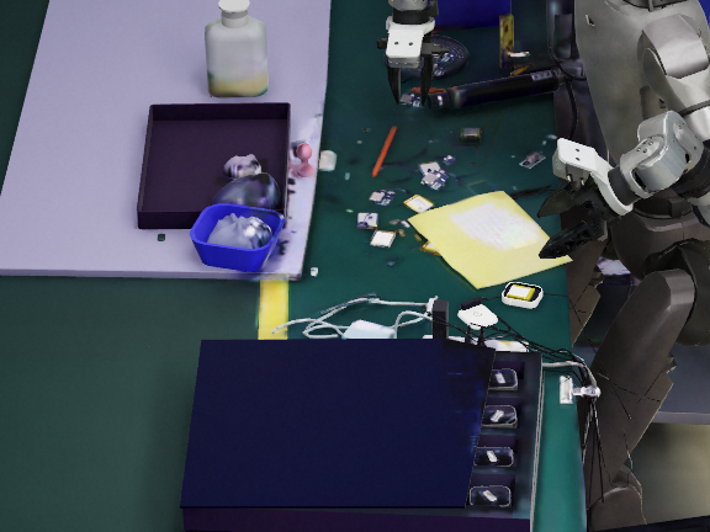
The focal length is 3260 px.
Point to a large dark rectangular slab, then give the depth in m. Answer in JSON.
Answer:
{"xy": [279, 434], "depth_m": 3.832}

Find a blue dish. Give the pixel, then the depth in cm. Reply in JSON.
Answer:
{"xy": [236, 261], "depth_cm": 422.1}

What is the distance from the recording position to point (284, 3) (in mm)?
4830

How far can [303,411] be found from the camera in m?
3.87

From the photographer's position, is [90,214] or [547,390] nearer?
[547,390]

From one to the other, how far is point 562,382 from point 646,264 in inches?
16.69

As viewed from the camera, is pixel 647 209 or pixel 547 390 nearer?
pixel 547 390

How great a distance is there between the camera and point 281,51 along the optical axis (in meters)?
4.71

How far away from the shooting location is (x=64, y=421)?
3.98 m

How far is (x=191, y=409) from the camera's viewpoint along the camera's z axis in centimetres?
399.8

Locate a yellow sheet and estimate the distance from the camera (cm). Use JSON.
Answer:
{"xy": [486, 233], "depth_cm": 431.1}

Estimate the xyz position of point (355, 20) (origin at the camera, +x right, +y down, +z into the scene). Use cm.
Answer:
(0.1, -36.3, 480.4)

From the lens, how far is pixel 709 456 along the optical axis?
516.2cm

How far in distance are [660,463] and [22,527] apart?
1.60 meters

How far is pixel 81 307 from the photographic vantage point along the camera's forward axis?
4191 millimetres

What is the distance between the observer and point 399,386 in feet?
12.82

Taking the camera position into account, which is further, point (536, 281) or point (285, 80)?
point (285, 80)

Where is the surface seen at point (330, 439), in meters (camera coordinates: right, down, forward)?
(-0.028, 0.203, 3.821)

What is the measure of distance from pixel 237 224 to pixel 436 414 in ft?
1.68

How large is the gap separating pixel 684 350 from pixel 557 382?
109.9cm
